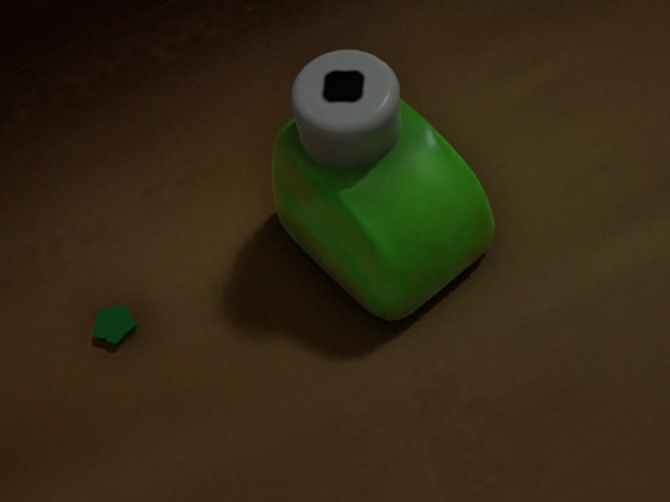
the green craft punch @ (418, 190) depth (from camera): 143 mm
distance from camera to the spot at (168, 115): 182 mm
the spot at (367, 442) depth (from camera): 145 mm
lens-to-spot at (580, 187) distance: 164 mm
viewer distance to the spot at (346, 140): 137 mm
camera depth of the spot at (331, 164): 143 mm
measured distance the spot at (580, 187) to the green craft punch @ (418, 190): 35 mm
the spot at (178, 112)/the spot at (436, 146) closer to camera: the spot at (436, 146)
